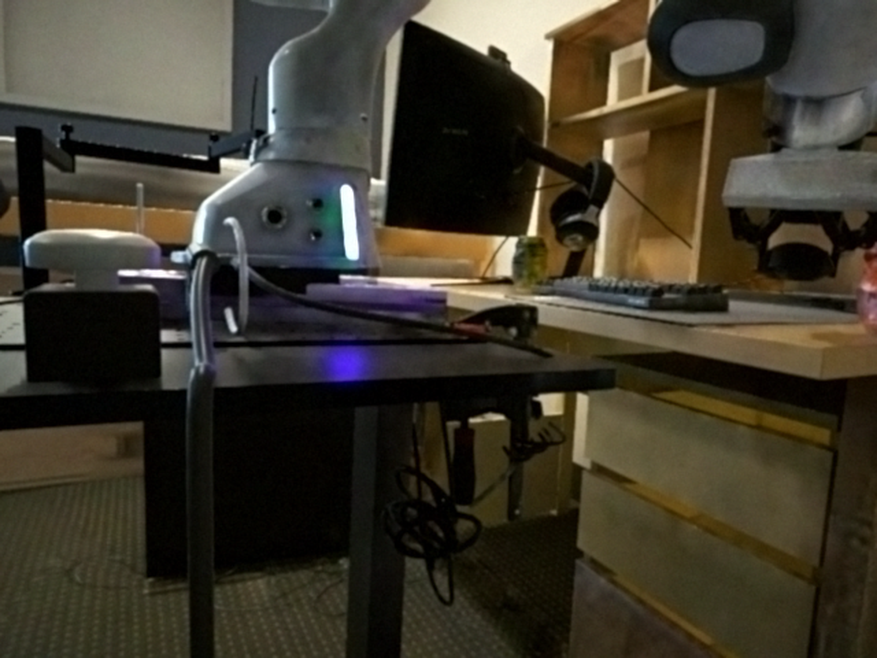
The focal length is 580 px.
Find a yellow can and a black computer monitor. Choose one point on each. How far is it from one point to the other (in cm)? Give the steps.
Yellow can: at (529, 269), depth: about 120.5 cm
Black computer monitor: at (476, 156), depth: about 133.3 cm
Gap across the image: about 28.8 cm
Depth gap = 133.3 - 120.5 = 12.8 cm
Distance = sqrt(gap across the image^2 + depth gap^2) = sqrt(28.8^2 + 12.8^2) = 31.5 cm
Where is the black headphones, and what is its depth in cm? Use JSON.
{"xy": [572, 215], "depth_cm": 132.9}
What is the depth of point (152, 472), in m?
1.45
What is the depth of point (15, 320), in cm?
53.7
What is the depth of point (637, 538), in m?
0.96
